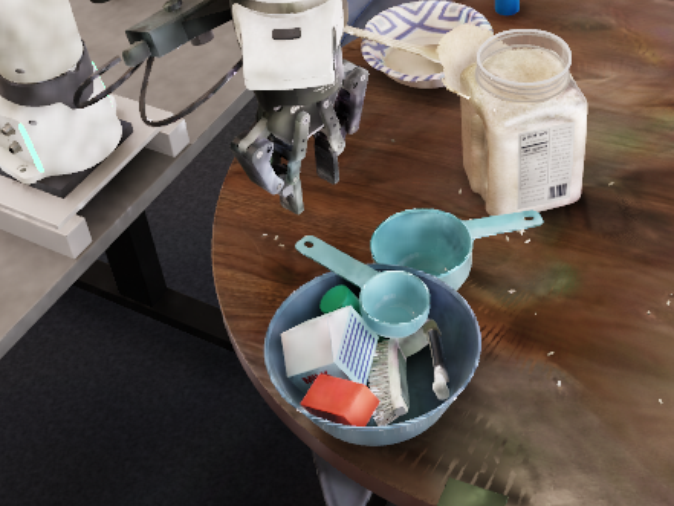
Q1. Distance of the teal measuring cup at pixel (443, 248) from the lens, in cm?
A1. Approx. 108.4 cm

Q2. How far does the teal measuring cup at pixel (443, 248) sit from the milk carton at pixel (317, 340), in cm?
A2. Approx. 19.6 cm

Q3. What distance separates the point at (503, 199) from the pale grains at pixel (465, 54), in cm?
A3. Approx. 14.4 cm

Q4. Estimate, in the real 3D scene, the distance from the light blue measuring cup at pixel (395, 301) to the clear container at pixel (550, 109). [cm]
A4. Approx. 22.5 cm

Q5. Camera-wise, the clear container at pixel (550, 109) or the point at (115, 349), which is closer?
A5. The clear container at pixel (550, 109)

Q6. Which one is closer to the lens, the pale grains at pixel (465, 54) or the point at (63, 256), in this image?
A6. The pale grains at pixel (465, 54)

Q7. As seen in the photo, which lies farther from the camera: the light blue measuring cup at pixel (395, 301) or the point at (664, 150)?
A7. The point at (664, 150)

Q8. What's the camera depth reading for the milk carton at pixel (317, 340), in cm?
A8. Approx. 94.5 cm

